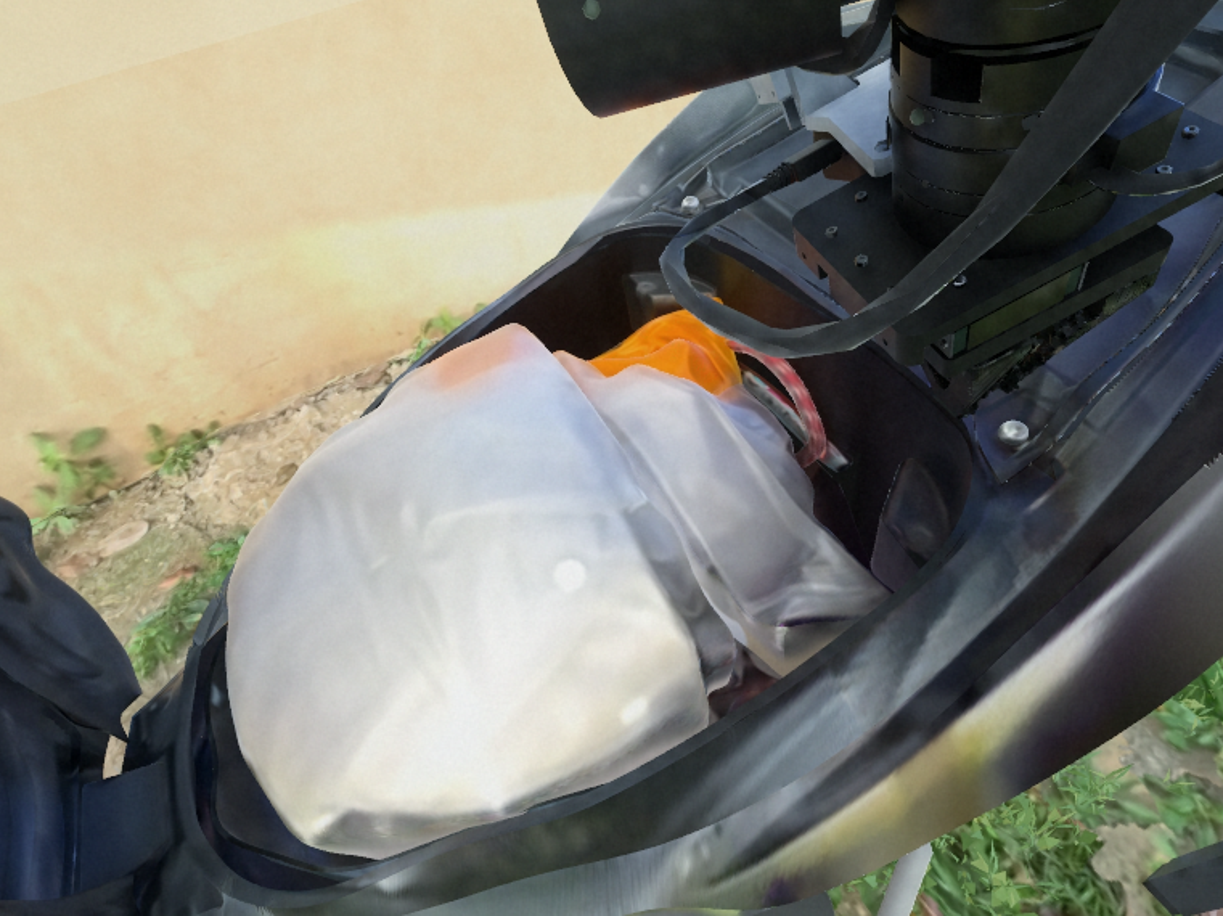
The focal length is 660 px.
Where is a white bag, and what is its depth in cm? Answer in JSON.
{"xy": [510, 574], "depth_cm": 26.9}
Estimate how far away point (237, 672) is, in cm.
27.8
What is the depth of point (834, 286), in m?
0.204
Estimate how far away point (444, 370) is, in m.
0.374
